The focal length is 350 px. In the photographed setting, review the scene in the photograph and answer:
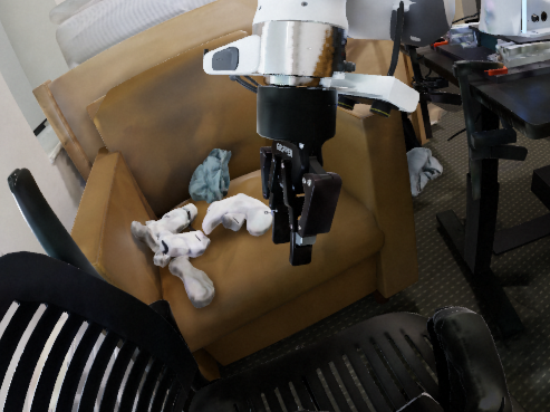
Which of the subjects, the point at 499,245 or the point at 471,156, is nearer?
the point at 471,156

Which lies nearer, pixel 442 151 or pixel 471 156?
pixel 471 156

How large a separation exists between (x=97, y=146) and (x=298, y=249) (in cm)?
112.3

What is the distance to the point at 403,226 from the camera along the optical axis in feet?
2.845

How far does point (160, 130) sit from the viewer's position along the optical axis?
1.068 m

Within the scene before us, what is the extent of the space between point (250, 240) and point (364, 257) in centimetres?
28.8

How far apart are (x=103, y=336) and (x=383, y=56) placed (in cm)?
149.3

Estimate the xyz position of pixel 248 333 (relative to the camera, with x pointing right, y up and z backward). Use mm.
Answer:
(-77, -352, -929)

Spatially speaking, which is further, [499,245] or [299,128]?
[499,245]

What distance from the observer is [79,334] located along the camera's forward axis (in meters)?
0.594

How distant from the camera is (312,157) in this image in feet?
0.994

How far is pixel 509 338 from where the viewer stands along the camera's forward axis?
81.5 cm

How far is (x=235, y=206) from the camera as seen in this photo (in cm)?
85.9

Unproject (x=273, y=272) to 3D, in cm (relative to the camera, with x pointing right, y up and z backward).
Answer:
(-0.3, -15.4, -80.1)

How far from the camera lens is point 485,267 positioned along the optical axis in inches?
38.54

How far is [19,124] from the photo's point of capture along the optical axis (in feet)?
2.901

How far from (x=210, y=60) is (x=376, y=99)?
159mm
